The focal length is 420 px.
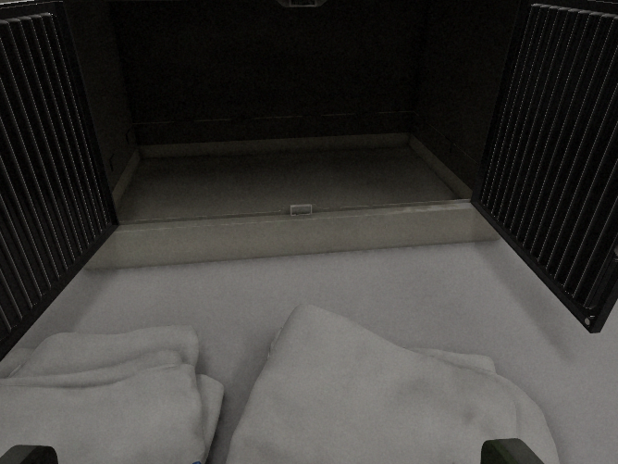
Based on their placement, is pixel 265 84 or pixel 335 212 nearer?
pixel 335 212

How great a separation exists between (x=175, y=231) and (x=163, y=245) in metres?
0.022

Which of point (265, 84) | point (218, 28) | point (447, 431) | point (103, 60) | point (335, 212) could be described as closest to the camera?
point (447, 431)

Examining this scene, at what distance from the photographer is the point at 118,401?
0.255 meters

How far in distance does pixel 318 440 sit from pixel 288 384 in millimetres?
36

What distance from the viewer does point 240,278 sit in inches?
16.84

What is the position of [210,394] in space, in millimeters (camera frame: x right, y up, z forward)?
(-68, -111, 289)

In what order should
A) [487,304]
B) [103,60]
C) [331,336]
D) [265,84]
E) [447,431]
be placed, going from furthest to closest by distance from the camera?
[265,84] > [103,60] > [487,304] > [331,336] > [447,431]

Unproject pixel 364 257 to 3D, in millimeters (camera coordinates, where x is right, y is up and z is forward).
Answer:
(59, -28, 461)

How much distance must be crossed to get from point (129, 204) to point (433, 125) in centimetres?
44.3

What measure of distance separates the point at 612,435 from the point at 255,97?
56.9 centimetres

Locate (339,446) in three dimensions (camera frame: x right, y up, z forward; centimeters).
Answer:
(1.7, -12.1, 24.1)

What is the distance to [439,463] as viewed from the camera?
238mm

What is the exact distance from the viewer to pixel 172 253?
43.6 centimetres

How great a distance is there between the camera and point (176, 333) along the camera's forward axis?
302 millimetres

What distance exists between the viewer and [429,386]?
0.893ft

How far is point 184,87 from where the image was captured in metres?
0.622

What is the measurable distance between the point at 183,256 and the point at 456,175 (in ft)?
1.211

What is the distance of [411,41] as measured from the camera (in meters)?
0.640

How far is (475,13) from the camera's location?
19.58 inches

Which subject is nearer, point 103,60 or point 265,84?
point 103,60

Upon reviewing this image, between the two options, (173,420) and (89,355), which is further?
(89,355)

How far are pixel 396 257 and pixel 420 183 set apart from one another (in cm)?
18.1
